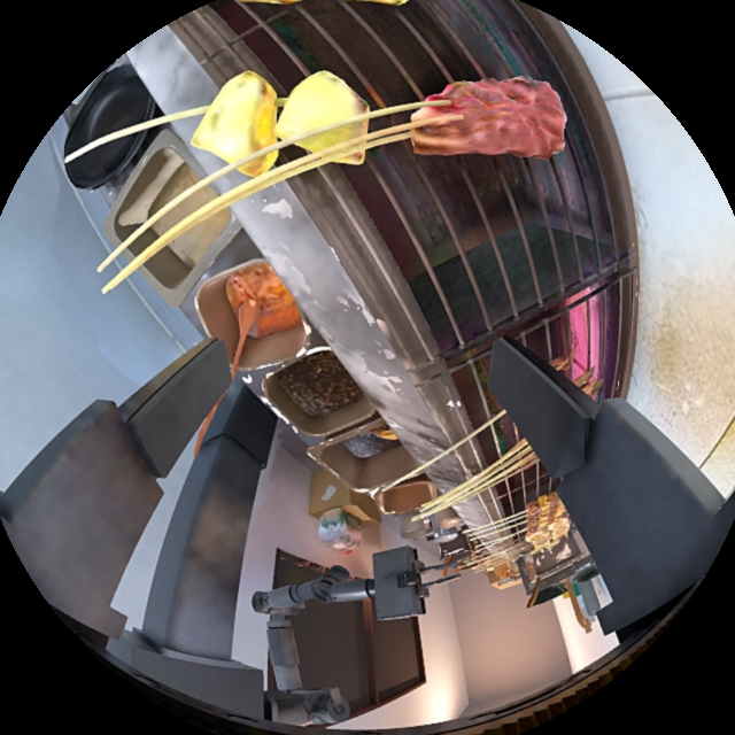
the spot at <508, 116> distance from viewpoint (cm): 7.1
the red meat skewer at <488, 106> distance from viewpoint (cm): 7.1
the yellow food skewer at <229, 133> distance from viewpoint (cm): 7.7
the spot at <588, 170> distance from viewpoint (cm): 13.1
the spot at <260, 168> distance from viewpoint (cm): 9.3
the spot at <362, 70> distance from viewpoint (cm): 17.1
